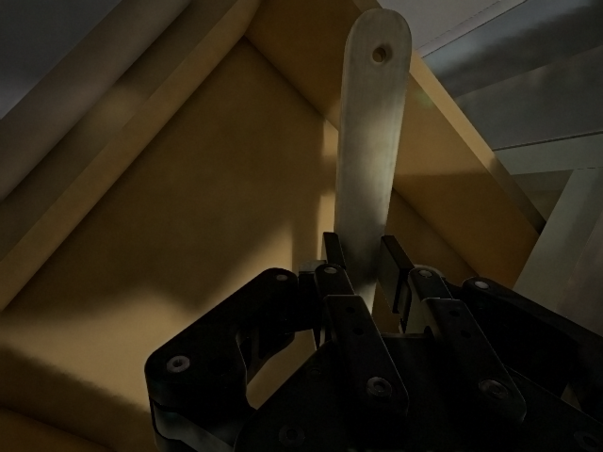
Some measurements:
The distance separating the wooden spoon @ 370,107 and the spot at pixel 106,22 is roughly 10.3 cm.
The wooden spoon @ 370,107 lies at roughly 15.1 cm from the camera.
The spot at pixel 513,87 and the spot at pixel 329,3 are 22.9 cm apart.
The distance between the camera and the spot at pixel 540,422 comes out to 7.3 cm.
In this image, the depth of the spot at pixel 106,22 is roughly 9.1 cm.
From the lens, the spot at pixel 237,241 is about 25.3 cm away.
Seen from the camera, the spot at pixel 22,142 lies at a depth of 9.9 cm.
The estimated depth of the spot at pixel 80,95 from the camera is 11.0 cm.
